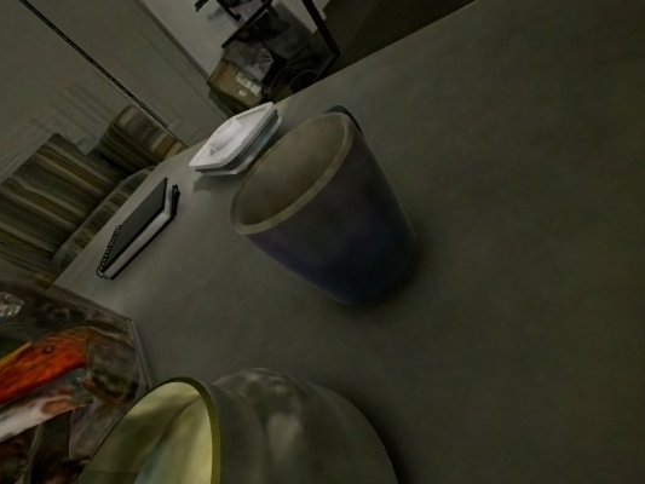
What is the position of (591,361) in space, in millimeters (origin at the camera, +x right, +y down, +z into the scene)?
(74, 33, 77)

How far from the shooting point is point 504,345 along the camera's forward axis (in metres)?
0.091

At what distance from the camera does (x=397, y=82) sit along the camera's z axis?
0.248 meters

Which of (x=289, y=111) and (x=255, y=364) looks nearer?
(x=255, y=364)

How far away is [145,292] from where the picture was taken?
0.320 metres

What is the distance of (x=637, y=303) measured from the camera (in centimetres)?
7.8

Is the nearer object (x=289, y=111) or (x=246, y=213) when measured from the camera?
(x=246, y=213)

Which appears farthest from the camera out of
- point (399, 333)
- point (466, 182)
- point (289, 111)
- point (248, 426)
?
point (289, 111)

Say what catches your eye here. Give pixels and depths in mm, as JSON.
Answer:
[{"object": "dark blue mug", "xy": [324, 234], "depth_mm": 94}, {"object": "white lid", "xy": [252, 133], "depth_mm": 331}, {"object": "black spiral notebook", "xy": [149, 218], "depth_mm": 422}]

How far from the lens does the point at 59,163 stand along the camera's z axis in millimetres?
1421

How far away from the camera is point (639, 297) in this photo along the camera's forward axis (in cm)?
7.8

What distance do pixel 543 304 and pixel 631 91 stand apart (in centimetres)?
10.1

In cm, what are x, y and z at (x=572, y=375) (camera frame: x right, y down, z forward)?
(6.9, 3.7, 7.8)

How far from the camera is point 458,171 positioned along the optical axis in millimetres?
146

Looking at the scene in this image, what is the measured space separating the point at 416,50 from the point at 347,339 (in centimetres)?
27.0

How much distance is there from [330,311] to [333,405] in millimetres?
59

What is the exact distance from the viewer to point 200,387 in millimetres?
69
